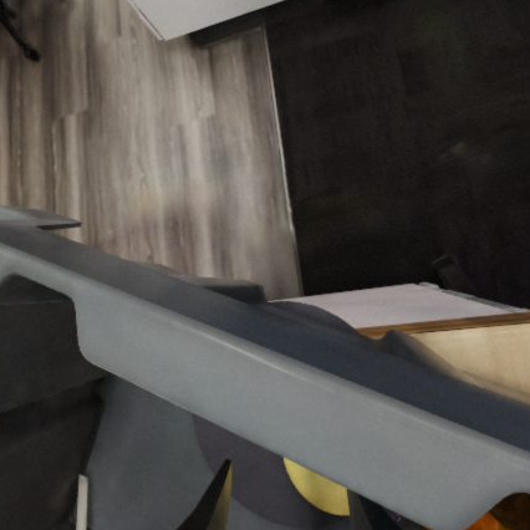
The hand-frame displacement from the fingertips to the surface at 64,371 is 16 cm left, 2 cm up and 8 cm forward.
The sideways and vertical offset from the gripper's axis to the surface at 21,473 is 18 cm left and 5 cm down.
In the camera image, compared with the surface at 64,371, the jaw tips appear lower.
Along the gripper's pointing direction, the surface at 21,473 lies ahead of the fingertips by 8 cm.
